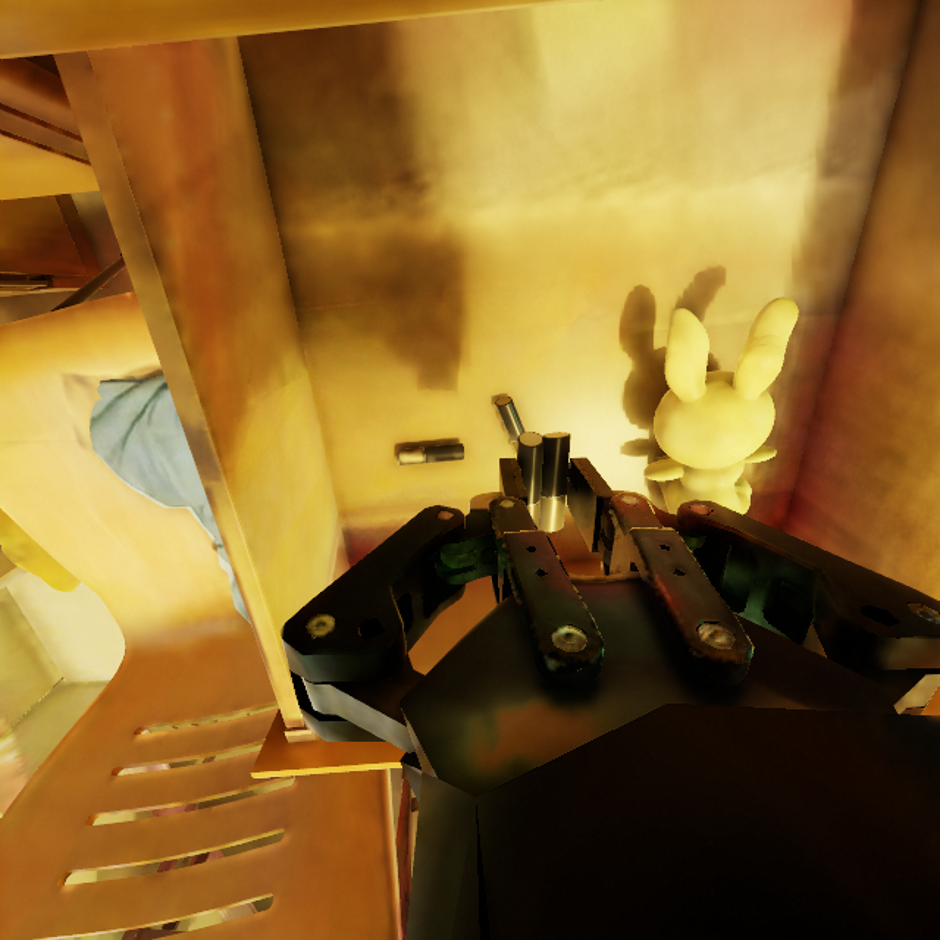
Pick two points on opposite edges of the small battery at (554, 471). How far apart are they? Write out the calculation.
Real size ≈ 4.3 cm
Edges: (553, 531), (556, 431)
Size in pixels = √((556 − 553)² + (531 − 431)²) = 100 px
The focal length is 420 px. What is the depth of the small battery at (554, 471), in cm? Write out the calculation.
Distance from the camera = focal length × real size ÷ size in pixels = 420 × 4.3 ÷ 100 = 18.1 cm
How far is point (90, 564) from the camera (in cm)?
51.4
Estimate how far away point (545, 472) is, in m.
0.17
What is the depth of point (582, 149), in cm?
20.8
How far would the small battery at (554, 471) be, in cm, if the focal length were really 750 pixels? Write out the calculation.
Distance from the camera = focal length × real size ÷ size in pixels = 750 × 4.3 ÷ 100 = 32.2 cm
